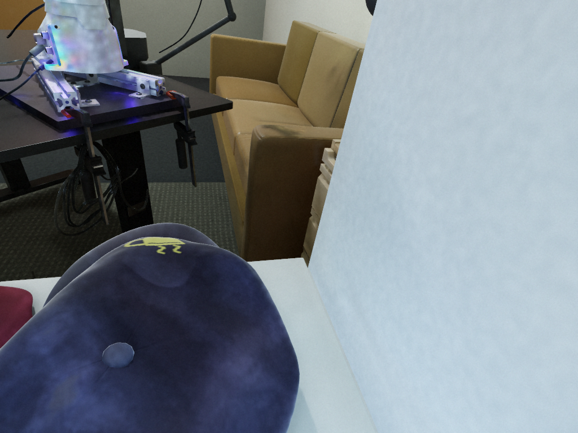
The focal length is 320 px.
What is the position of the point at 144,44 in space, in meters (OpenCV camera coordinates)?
(-0.489, -0.583, 1.080)

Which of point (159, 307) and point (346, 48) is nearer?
point (159, 307)

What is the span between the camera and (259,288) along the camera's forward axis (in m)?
0.251

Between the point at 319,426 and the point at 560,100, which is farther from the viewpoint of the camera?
the point at 319,426

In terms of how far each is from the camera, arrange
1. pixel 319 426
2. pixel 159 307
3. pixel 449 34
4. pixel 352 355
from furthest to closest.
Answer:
1. pixel 352 355
2. pixel 319 426
3. pixel 159 307
4. pixel 449 34

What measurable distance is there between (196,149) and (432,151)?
7.614ft

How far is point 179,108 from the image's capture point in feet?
2.754

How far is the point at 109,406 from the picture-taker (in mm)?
134

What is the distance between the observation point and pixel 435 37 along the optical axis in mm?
173

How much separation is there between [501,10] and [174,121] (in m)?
0.783

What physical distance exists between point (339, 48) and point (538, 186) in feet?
5.759

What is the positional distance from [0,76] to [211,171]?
1.319 m

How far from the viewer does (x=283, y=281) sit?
13.87 inches

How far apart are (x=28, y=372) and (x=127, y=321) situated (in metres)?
0.043

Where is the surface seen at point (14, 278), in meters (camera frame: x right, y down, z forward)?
(-1.052, 0.237, 1.223)

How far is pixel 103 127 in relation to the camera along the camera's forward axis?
679 millimetres

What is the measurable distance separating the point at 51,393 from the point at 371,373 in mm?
206

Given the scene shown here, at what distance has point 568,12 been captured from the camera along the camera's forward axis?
0.371ft

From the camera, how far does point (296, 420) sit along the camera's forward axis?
241 millimetres

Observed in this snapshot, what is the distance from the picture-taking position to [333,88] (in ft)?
5.413

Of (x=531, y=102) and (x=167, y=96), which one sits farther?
(x=167, y=96)

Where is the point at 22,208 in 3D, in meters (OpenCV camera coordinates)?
(-1.303, -0.040, 1.557)

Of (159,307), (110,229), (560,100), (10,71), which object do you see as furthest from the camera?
(110,229)
